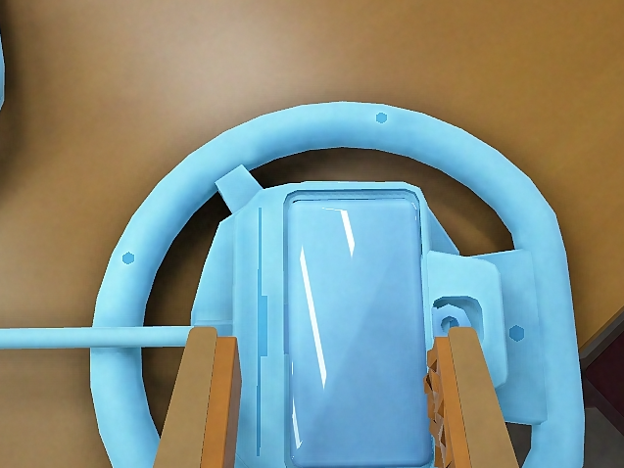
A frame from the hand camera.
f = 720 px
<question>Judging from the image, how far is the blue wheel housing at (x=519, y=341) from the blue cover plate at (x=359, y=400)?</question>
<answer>39 millimeters.</answer>
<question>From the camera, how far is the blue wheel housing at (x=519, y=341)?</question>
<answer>146 millimeters.</answer>
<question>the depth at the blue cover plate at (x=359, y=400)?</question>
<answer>128 millimeters.</answer>
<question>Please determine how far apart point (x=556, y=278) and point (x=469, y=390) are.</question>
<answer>54 millimeters.</answer>
